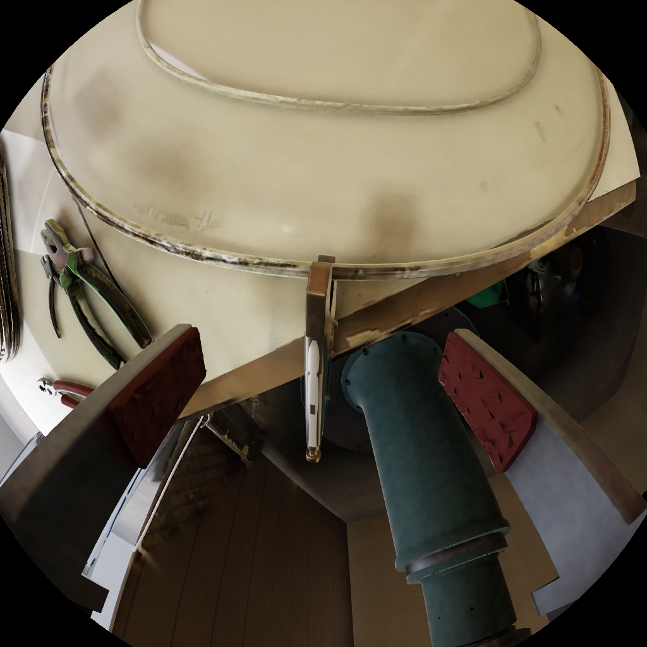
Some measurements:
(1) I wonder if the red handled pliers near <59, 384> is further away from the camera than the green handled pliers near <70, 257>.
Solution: Yes.
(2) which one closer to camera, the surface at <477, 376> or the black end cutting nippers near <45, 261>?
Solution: surface at <477, 376>
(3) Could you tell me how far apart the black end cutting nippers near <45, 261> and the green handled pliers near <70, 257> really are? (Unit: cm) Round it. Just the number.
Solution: 6
